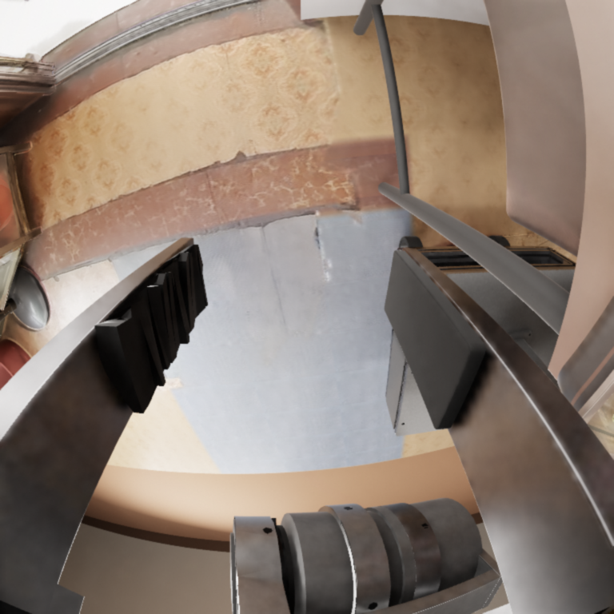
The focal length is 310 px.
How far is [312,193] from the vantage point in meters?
0.905

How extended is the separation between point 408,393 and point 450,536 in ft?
2.162

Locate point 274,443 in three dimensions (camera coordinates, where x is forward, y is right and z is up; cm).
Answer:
(148.7, -16.7, -70.1)

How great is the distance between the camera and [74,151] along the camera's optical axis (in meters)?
0.788

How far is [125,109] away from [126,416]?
1.104 meters

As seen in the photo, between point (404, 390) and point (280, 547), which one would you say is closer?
point (280, 547)

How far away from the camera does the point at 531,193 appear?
0.278 metres

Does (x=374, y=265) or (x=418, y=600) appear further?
(x=374, y=265)

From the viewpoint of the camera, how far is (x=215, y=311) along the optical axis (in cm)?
110.6

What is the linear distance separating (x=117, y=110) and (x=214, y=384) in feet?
3.751

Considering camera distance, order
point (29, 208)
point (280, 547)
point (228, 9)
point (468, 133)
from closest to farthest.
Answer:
point (280, 547) < point (228, 9) < point (468, 133) < point (29, 208)

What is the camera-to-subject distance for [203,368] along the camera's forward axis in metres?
1.239

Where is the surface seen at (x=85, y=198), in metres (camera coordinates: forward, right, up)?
(0.877, -0.803, 0.392)

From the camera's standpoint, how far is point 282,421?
55.11 inches

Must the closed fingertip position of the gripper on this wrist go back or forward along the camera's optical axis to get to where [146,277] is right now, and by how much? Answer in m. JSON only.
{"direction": "back", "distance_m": 0.031}

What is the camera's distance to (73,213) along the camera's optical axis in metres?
0.898

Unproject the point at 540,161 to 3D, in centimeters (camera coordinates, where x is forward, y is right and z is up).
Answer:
(24.3, 25.4, 15.7)

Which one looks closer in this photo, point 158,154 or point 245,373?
point 158,154

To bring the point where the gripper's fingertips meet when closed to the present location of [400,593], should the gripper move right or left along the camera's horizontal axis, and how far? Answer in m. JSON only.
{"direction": "right", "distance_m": 0.053}

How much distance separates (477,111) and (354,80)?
0.416 metres

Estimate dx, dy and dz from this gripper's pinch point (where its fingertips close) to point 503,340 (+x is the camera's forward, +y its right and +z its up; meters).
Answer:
(-0.045, 0.034, -0.014)

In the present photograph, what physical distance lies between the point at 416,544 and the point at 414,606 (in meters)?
0.038

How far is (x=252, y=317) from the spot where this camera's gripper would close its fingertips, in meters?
1.052

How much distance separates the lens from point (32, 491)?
0.84 inches

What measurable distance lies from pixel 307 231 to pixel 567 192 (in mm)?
802

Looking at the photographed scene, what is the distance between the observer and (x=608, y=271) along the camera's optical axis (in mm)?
133

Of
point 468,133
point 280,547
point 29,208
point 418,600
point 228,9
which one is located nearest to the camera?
point 418,600
